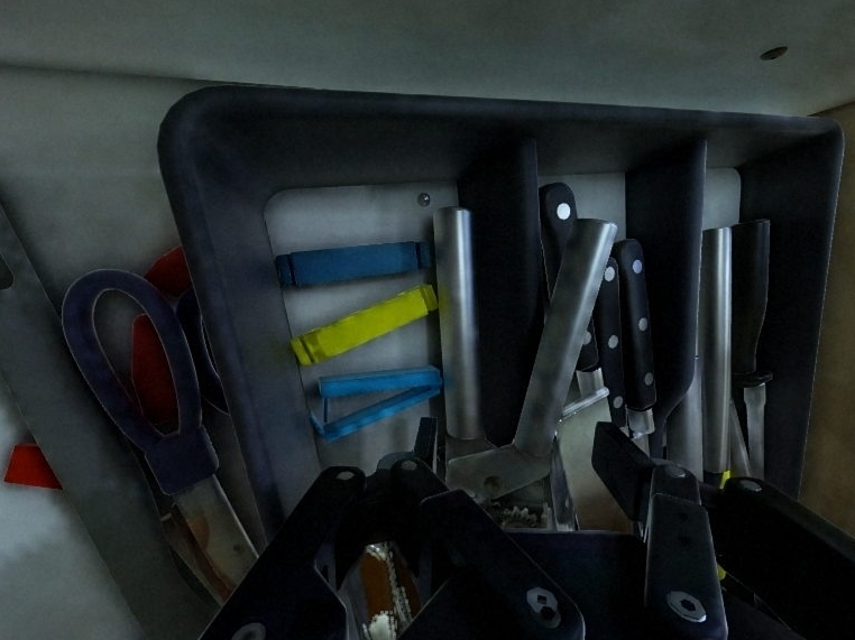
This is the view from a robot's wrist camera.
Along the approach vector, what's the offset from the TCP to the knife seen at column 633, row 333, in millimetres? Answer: It's 52 mm.
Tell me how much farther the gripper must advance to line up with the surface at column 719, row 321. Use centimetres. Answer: 7.6 cm more.
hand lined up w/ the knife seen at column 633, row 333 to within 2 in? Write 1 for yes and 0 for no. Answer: 0
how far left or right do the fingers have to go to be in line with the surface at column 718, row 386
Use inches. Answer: About 5.8 in right, I think.
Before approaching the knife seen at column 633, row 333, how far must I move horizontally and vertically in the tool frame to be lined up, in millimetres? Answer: It's 77 mm right and 36 mm up in the gripper's frame.
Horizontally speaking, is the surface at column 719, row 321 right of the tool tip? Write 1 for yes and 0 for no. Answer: 1
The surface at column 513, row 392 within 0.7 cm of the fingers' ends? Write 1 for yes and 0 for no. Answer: 0
